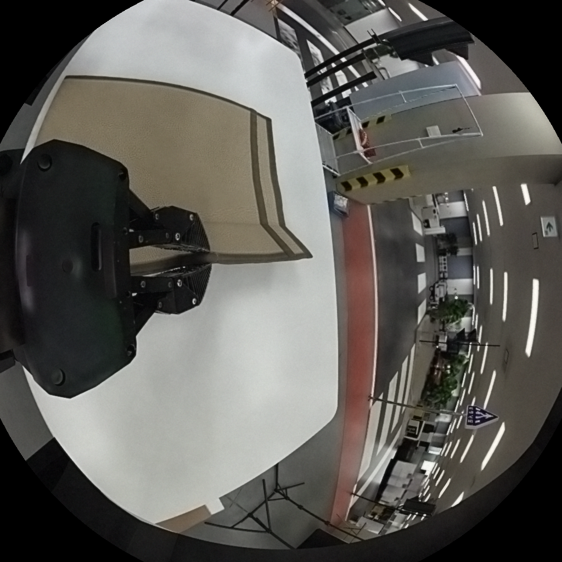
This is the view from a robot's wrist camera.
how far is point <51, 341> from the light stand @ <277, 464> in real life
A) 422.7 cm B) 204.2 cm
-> B)
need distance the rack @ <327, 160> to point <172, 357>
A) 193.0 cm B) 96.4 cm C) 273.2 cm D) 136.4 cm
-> A)
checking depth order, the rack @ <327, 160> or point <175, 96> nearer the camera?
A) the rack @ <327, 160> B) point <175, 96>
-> B)
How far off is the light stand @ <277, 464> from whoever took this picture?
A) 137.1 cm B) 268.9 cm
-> A)
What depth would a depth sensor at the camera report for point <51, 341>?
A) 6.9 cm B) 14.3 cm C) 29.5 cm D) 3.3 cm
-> D)
